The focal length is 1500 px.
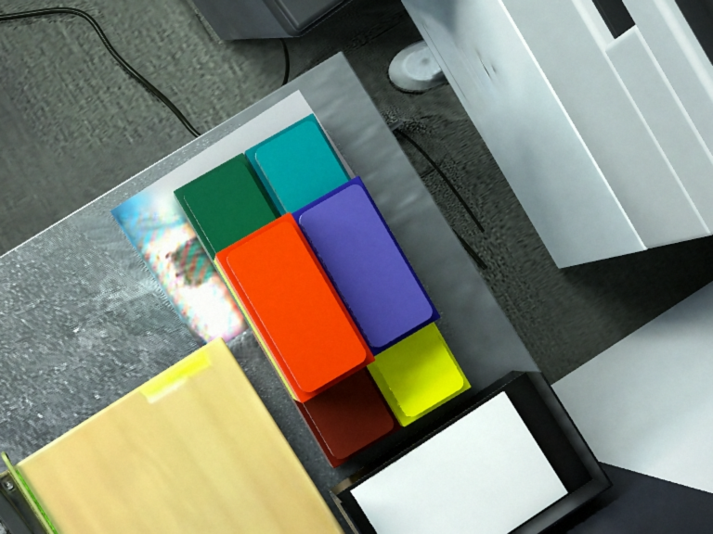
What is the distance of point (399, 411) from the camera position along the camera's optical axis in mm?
1781

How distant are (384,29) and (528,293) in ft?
1.816

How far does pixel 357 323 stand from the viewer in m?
1.704

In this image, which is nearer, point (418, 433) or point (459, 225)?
point (418, 433)

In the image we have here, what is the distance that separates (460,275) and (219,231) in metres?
0.316

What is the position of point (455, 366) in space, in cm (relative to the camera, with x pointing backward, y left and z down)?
(-177.2, -11.7, 11.8)

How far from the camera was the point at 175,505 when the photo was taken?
1760 millimetres

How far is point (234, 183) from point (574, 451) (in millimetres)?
515

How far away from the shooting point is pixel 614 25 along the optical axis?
6.260ft

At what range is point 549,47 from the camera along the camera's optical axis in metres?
2.105

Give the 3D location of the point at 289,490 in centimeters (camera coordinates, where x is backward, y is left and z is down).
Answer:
(-177.6, 8.0, 26.6)

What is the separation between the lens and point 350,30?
274.3 centimetres

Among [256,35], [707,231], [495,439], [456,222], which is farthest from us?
[456,222]

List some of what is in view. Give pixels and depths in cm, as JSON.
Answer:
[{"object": "orange-red block", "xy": [307, 349], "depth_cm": 162.4}, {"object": "black cord", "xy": [89, 18], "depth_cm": 268.1}]

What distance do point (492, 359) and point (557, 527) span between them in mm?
227

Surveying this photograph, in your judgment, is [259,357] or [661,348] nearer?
[259,357]

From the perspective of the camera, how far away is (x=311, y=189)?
1.765 meters

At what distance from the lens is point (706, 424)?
5.952 feet
